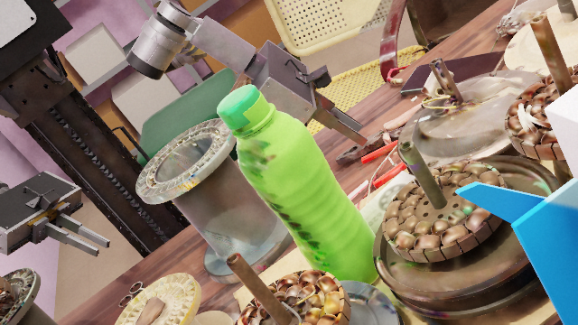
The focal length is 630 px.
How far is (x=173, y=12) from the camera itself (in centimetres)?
82.5

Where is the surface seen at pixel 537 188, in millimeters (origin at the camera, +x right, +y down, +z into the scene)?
(244, 25, 622)

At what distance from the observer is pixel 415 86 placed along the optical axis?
1007 mm

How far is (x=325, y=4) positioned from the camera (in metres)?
1.89

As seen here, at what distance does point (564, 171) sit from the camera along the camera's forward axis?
24.33 inches

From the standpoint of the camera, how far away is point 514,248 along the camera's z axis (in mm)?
578

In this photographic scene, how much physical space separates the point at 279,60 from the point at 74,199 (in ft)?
1.38

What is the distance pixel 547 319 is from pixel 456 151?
0.23 m

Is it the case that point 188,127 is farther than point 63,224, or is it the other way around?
point 188,127

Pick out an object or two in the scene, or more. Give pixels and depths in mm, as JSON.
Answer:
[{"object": "green water bottle", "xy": [280, 151], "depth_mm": 620}]

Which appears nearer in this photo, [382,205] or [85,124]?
[382,205]

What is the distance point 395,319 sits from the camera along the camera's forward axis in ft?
1.96

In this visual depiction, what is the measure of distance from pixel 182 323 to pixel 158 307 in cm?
5.6

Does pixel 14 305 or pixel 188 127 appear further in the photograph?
pixel 188 127

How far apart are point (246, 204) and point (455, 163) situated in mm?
312

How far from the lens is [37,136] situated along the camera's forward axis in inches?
54.35

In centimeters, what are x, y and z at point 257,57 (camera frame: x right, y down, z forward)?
(-4.3, -14.5, 87.4)

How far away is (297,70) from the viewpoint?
0.92 metres
